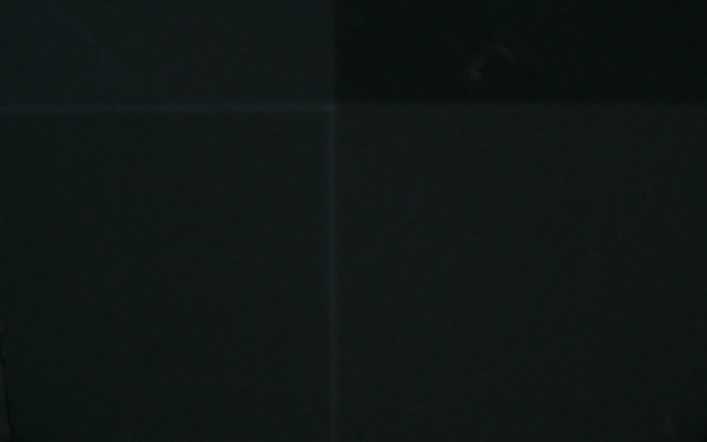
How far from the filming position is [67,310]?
92 millimetres

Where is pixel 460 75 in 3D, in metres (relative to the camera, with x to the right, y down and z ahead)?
(0.009, -0.013, 0.086)

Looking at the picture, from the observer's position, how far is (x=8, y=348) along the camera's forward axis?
92 mm

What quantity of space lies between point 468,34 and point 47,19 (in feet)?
0.12

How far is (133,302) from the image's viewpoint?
0.300 feet

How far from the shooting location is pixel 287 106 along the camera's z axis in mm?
87

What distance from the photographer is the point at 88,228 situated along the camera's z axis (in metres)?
0.09

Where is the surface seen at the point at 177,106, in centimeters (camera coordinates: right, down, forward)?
(-1.6, -1.0, 8.7)

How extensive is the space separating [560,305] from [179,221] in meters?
0.04

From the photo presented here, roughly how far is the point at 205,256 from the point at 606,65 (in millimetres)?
40

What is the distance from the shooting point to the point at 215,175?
0.09m

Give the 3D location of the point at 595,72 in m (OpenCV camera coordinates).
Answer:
(0.021, -0.013, 0.086)

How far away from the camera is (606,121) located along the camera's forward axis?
8.7cm

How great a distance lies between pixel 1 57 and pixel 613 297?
0.195ft

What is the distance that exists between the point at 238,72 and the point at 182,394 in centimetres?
3.1

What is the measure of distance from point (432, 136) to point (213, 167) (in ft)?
0.07

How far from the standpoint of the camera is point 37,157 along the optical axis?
0.09 meters

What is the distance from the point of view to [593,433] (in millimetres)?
95
